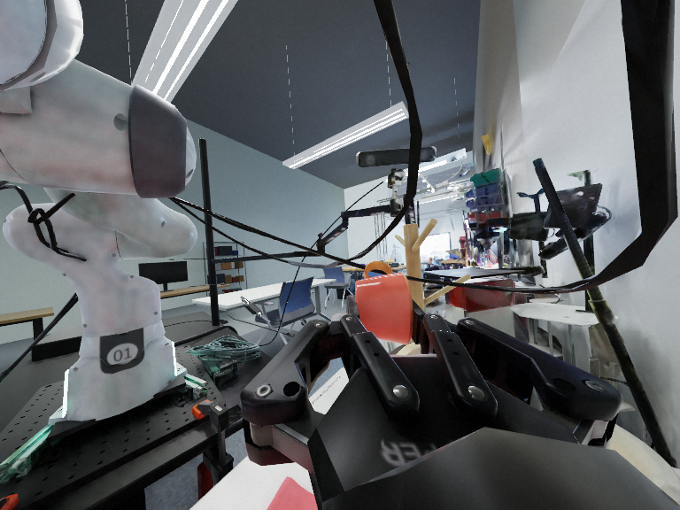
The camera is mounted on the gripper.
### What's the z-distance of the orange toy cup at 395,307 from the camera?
Looks like 0.141 meters.

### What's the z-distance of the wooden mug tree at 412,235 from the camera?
Looks like 0.313 meters.

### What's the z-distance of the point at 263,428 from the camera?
Looks like 0.068 meters.

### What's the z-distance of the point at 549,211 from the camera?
Looks like 0.895 meters.

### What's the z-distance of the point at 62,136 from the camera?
Looks like 0.146 meters.

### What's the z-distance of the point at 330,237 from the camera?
Looks like 0.670 meters.

